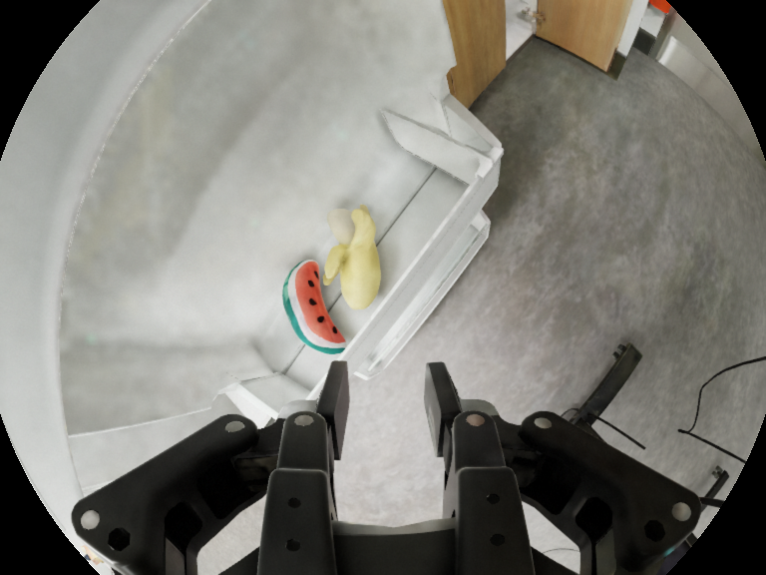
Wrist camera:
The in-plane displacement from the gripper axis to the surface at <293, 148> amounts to 0.092 meters to the left and 0.149 meters up.
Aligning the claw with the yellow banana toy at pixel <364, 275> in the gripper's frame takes 0.023 meters to the left and 0.013 meters up.
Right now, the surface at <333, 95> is 0.268 meters from the gripper tips.
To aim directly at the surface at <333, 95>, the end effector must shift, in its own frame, up.
